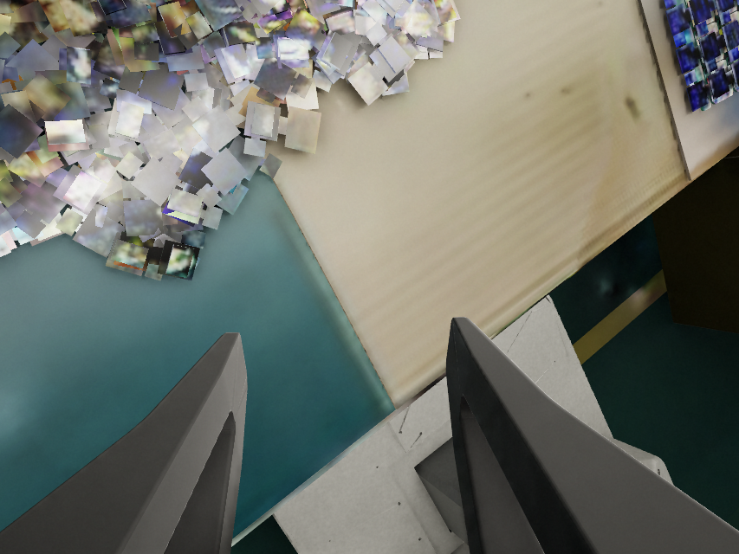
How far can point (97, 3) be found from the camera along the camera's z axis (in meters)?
0.193

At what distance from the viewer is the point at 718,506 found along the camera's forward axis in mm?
1480

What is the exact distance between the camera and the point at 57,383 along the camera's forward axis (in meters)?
0.201

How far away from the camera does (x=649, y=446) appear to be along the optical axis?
53.90 inches

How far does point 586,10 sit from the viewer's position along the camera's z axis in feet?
0.910

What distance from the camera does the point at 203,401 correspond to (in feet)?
0.288

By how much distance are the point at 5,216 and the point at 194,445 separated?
144 millimetres

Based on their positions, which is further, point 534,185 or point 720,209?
point 720,209

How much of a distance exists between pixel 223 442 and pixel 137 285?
0.119 meters

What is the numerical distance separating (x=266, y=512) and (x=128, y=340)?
8.6cm

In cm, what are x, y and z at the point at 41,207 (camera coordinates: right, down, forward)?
(-10.6, -2.2, 19.3)

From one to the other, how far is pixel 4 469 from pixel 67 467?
0.019 meters

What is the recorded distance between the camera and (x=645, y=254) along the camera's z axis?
1321 mm

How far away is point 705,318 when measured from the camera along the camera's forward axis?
128.5 cm

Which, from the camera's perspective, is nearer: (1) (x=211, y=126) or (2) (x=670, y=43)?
(1) (x=211, y=126)

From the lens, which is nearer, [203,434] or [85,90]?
[203,434]

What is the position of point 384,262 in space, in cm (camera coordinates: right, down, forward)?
(0.6, -0.6, 24.5)
